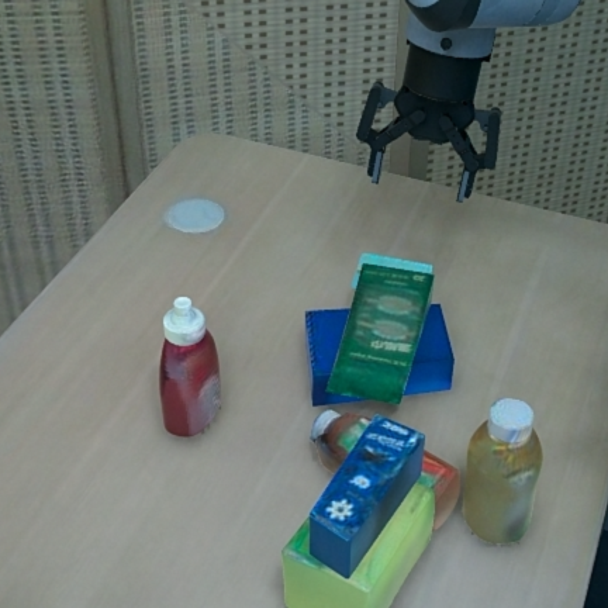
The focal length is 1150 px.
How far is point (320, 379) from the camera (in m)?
1.221
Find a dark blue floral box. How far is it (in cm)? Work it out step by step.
Pixel: (399, 455)
Edge pixels: (320, 561), (409, 427)
Size in the image = √((409 − 320)² + (561 − 427)²) = 161 px
Physical size ≈ 14.4 cm
Depth = focal length × physical size ÷ size in the image = 1150 × 14.4 ÷ 161 = 102.9 cm
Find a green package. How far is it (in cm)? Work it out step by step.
Pixel: (382, 349)
Edge pixels: (347, 320), (419, 338)
Size in the image = √((419 − 347)² + (338 − 320)²) = 74 px
Physical size ≈ 7.9 cm
Depth = focal length × physical size ÷ size in the image = 1150 × 7.9 ÷ 74 = 122.8 cm
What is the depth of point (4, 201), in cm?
184.2
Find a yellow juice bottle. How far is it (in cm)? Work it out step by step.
Pixel: (513, 472)
Edge pixels: (465, 477), (536, 490)
Size in the image = √((536 − 465)² + (490 − 477)²) = 72 px
Physical size ≈ 6.8 cm
Depth = focal length × physical size ÷ size in the image = 1150 × 6.8 ÷ 72 = 108.6 cm
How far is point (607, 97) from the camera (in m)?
2.046
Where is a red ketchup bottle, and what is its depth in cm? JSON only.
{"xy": [178, 369], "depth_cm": 114.1}
